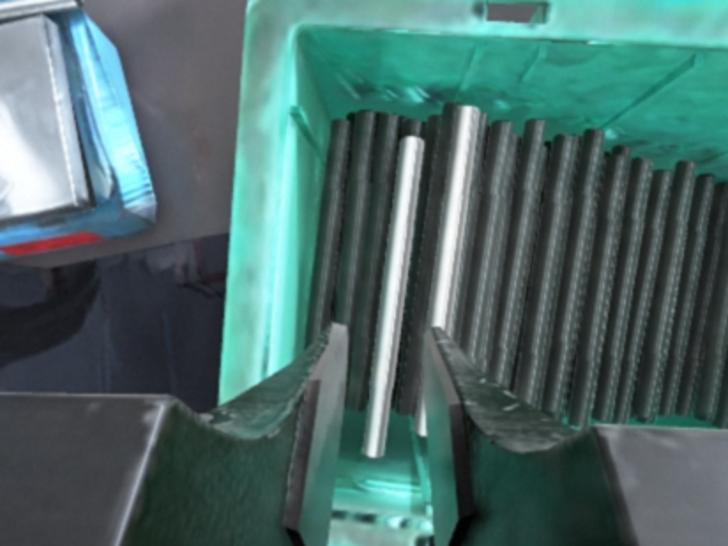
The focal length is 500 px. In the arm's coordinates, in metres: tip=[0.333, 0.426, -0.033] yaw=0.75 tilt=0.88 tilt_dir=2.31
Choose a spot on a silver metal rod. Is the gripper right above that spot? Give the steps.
Silver metal rod: pixel (462, 184)
Where the gripper would land: (383, 309)
Offset right in the image ≈ 0.031 m
Offset up in the image ≈ 0.051 m
Image right, in the arm's axes = (cos(yaw), sin(yaw)) = (cos(0.75), sin(0.75)) = (0.732, 0.682)
Image up, in the arm's axes = (-sin(yaw), cos(yaw)) = (-0.682, 0.732)
Move = offset right × image right + offset up × image up = 0.031 × (0.732, 0.682) + 0.051 × (-0.682, 0.732) = (-0.012, 0.058) m
New position = tip + move = (0.333, 0.426) + (-0.012, 0.058) = (0.321, 0.484) m
Distance to move = √((-0.012)² + 0.058²) = 0.059 m
Lined up (within 0.02 m)? 0.059 ≥ 0.02, so no
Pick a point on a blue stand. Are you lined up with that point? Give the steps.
Blue stand: pixel (69, 181)
Where the gripper would land: (383, 309)
Offset right in the image ≈ -0.178 m
Offset up in the image ≈ 0.064 m
Image right, in the arm's axes = (cos(yaw), sin(yaw)) = (cos(0.75), sin(0.75)) = (0.732, 0.682)
Image up, in the arm's axes = (-sin(yaw), cos(yaw)) = (-0.682, 0.732)
Move = offset right × image right + offset up × image up = -0.178 × (0.732, 0.682) + 0.064 × (-0.682, 0.732) = (-0.174, -0.075) m
New position = tip + move = (0.333, 0.426) + (-0.174, -0.075) = (0.159, 0.351) m
Distance to move = √((-0.174)² + (-0.075)²) = 0.189 m
Lined up (within 0.02 m)? 0.189 ≥ 0.02, so no
